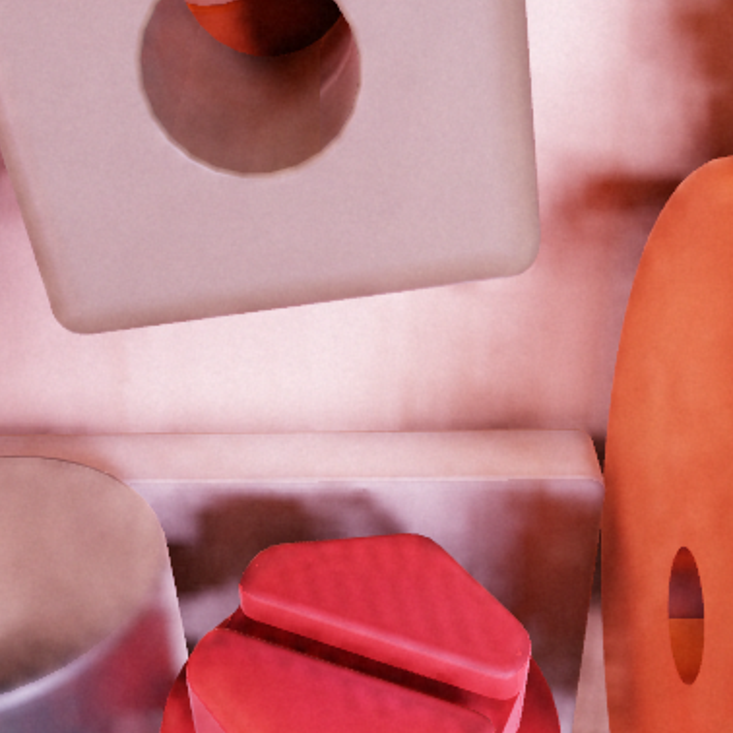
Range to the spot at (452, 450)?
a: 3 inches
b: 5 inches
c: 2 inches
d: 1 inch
b
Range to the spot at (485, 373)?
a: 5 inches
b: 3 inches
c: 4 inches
a
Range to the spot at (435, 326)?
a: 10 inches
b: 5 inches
b
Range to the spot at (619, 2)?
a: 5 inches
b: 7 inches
a
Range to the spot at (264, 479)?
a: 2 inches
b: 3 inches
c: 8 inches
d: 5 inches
d
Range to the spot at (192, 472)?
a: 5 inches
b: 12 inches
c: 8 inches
a
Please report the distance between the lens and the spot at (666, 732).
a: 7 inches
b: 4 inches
b
